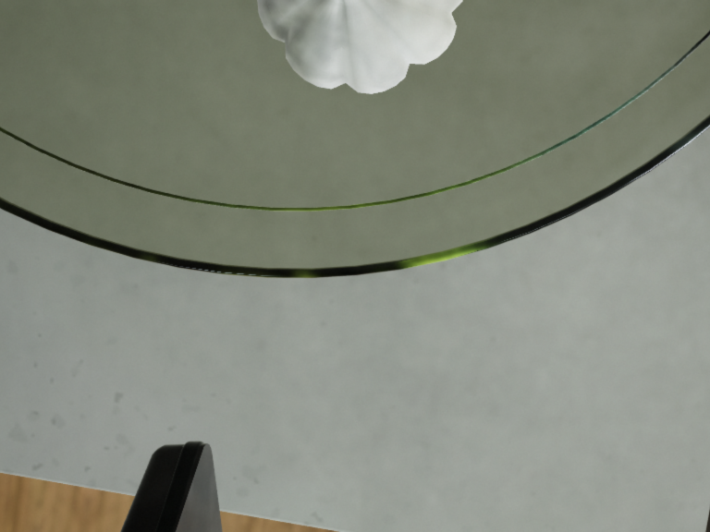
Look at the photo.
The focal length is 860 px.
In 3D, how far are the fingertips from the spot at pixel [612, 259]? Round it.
Close to 23 centimetres.
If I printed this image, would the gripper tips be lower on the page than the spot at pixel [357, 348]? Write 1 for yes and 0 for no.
1.
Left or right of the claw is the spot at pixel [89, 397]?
left
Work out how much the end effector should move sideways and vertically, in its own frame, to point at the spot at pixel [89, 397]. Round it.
Move 13 centimetres left and 13 centimetres down.
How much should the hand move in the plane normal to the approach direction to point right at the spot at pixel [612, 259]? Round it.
It's 7 centimetres right and 8 centimetres down.
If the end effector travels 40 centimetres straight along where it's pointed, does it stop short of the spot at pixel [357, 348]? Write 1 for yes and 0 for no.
0
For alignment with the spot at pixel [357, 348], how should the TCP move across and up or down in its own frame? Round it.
It's 3 centimetres left and 11 centimetres down in the gripper's frame.
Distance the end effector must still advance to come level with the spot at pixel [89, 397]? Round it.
About 18 centimetres.
